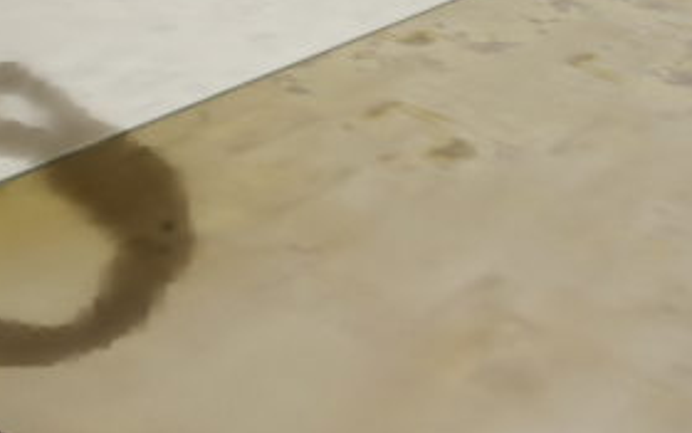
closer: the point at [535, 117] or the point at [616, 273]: The point at [616, 273]
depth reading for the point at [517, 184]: 10.7 inches
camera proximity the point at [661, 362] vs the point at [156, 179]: The point at [661, 362]
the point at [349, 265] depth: 9.3 inches
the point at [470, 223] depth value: 10.0 inches
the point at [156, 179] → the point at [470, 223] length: 3.2 inches
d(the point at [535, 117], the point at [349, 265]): 4.0 inches
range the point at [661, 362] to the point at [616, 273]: 1.3 inches
